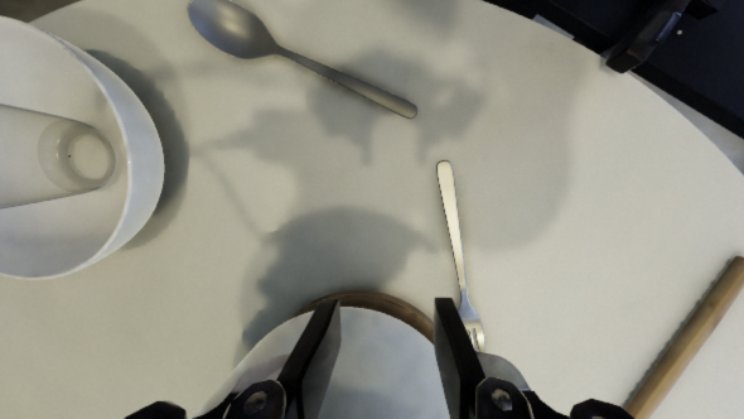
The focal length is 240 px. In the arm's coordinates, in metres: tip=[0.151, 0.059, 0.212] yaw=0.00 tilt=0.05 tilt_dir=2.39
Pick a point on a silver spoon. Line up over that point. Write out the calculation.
Silver spoon: at (235, 28)
Going straight down, the gripper lands at: (397, 233)
Gap right in the image ≈ -0.131 m
Gap up in the image ≈ 0.173 m
Image right, in the arm's axes = (cos(yaw), sin(yaw)) = (cos(0.00), sin(0.00)) = (1.000, 0.000)
Image up, in the arm's axes = (-sin(yaw), cos(yaw)) = (0.000, 1.000)
Move = gap right × image right + gap up × image up = -0.131 × (1.000, 0.000) + 0.173 × (0.000, 1.000) = (-0.131, 0.173) m
New position = tip + move = (0.151, 0.059) + (-0.131, 0.173) = (0.020, 0.232) m
Distance to move = √((-0.131)² + 0.173²) = 0.217 m
Lined up to begin with (within 0.02 m)? 0.217 ≥ 0.02, so no
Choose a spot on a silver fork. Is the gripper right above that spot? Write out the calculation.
Silver fork: at (474, 321)
Going straight down, the gripper lands at: (397, 233)
Gap right in the image ≈ 0.072 m
Gap up in the image ≈ -0.083 m
Image right, in the arm's axes = (cos(yaw), sin(yaw)) = (cos(0.00), sin(0.00)) = (1.000, 0.000)
Image up, in the arm's axes = (-sin(yaw), cos(yaw)) = (0.000, 1.000)
Move = gap right × image right + gap up × image up = 0.072 × (1.000, 0.000) + (-0.083) × (0.000, 1.000) = (0.072, -0.083) m
New position = tip + move = (0.151, 0.059) + (0.072, -0.083) = (0.223, -0.024) m
Distance to move = √(0.072² + (-0.083)²) = 0.110 m
Lined up (within 0.02 m)? 0.110 ≥ 0.02, so no
